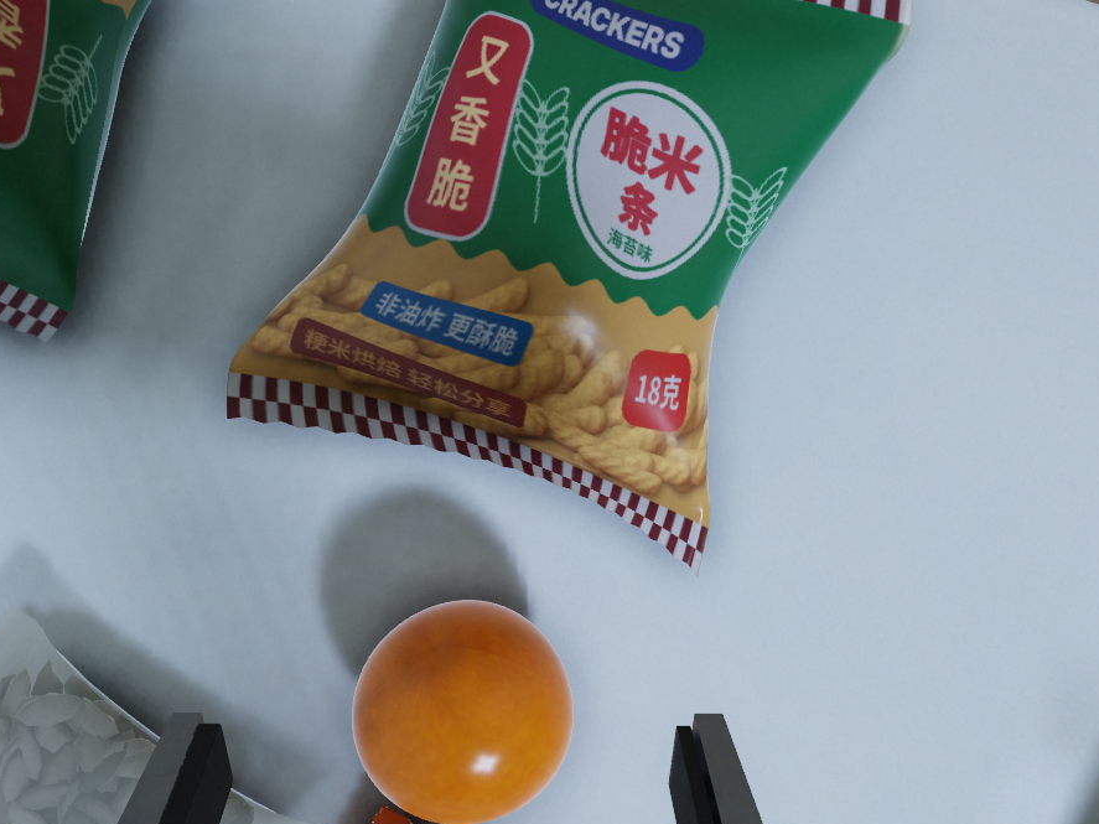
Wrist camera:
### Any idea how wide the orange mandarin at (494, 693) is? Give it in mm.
Around 45mm

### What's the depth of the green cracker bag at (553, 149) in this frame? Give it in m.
Around 0.17m

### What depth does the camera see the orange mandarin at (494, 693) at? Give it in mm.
Around 170mm

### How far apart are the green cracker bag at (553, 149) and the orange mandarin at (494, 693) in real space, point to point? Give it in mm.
Around 103mm

